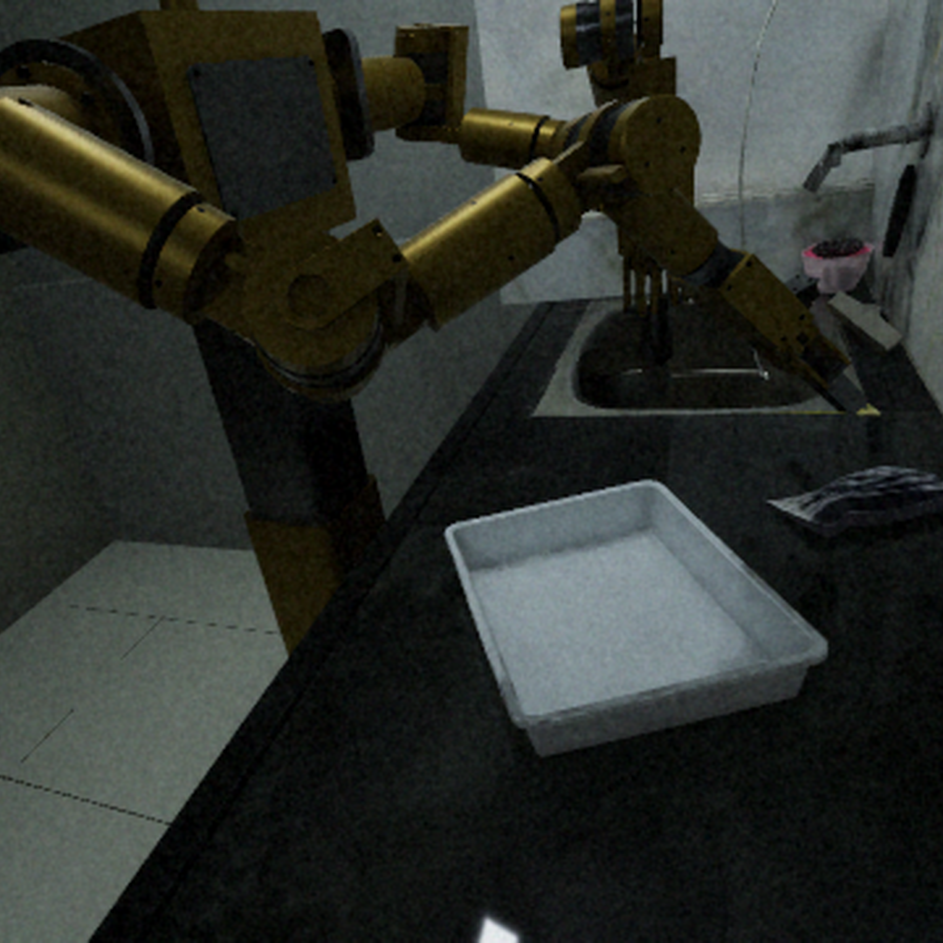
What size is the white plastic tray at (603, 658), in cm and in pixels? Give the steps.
Actual span ~ 24.3 cm
Edge pixels: (482, 644), (760, 578)
Span in the image = sqrt((760 - 482)**2 + (644 - 578)**2) = 286 px
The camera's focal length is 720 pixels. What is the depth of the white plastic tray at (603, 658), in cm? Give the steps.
Distance from the camera = focal length * actual span / span in the image = 720 * 24.3 / 286 = 61.2 cm
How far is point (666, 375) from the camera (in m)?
0.89
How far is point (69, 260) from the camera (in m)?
0.45
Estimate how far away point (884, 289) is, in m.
1.14
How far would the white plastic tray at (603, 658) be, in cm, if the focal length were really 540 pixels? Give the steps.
Distance from the camera = focal length * actual span / span in the image = 540 * 24.3 / 286 = 45.9 cm
